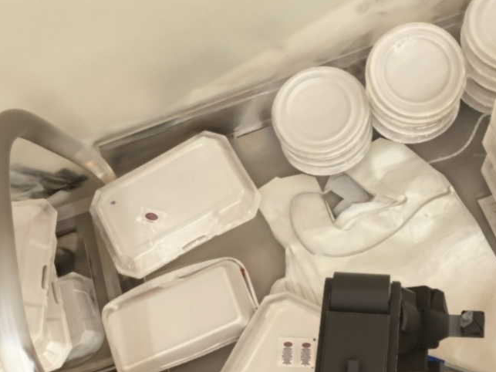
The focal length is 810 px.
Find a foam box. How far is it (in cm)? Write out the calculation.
Pixel: (202, 188)
Endpoints: (104, 241), (242, 166)
Span in the image = √((242 − 104)² + (241 − 166)²) = 157 px
True span ≈ 22.9 cm
Depth = focal length × true span / span in the image = 810 × 22.9 / 157 = 118.1 cm
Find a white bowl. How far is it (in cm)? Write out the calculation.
Pixel: (426, 86)
Endpoints: (365, 72), (466, 72)
Span in the image = 466 − 365 = 101 px
True span ≈ 13.7 cm
Depth = focal length × true span / span in the image = 810 × 13.7 / 101 = 109.9 cm
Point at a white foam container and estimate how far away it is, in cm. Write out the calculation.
Pixel: (204, 309)
Endpoints: (108, 343), (253, 288)
Span in the image = √((253 − 108)² + (343 − 288)²) = 155 px
True span ≈ 21.2 cm
Depth = focal length × true span / span in the image = 810 × 21.2 / 155 = 110.8 cm
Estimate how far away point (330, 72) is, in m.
1.151
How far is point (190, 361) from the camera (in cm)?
116.9
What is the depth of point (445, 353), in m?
1.097
